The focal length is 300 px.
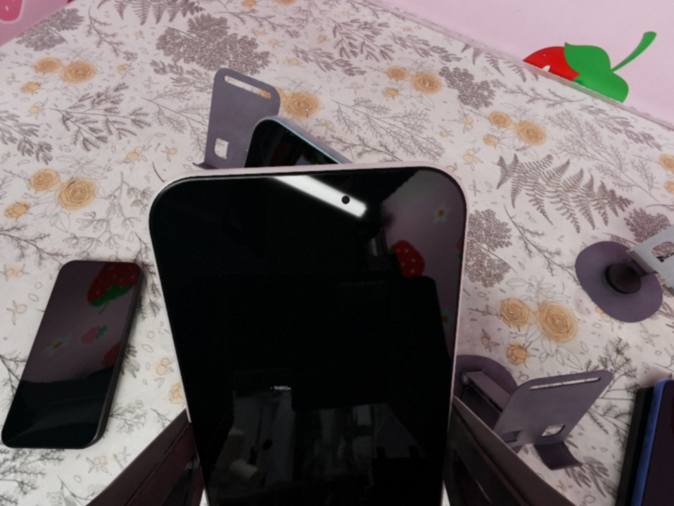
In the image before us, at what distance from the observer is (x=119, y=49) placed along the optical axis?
0.390m

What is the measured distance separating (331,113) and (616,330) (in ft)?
1.242

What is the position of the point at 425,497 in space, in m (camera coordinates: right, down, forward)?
(0.027, 0.075, 0.094)

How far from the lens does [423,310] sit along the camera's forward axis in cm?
7.5

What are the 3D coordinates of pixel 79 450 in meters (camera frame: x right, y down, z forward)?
(-0.197, 0.150, 0.228)

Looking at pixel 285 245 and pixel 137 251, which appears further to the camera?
pixel 137 251

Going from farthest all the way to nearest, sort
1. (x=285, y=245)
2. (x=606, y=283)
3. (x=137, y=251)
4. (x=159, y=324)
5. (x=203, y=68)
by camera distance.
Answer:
1. (x=203, y=68)
2. (x=606, y=283)
3. (x=137, y=251)
4. (x=159, y=324)
5. (x=285, y=245)

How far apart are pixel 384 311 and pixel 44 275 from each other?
346 mm

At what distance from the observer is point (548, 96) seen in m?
0.414

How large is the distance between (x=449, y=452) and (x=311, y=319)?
0.186 feet

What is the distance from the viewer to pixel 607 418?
0.266 metres

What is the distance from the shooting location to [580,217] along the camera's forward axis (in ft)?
1.126

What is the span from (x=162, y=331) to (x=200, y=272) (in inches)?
9.54

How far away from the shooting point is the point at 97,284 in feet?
0.865

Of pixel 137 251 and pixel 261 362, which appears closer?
pixel 261 362

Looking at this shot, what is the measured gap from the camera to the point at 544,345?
11.25 inches

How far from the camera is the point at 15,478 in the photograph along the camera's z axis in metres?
0.219

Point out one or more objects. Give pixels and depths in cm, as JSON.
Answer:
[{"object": "grey phone stand", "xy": [632, 284], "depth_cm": 30.7}, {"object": "black smartphone", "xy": [639, 407], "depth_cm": 26.4}]
